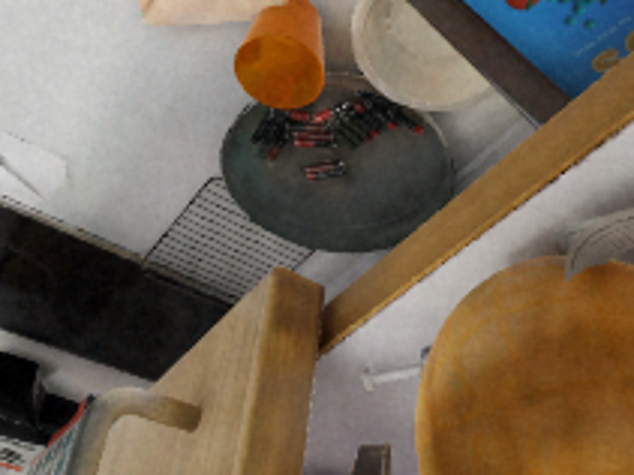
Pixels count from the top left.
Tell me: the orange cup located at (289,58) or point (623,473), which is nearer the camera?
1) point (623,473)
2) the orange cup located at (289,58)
1) point (623,473)
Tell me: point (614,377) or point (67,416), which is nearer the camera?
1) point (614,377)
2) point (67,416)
1) point (614,377)
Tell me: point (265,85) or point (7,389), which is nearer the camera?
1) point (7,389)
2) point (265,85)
2) point (265,85)
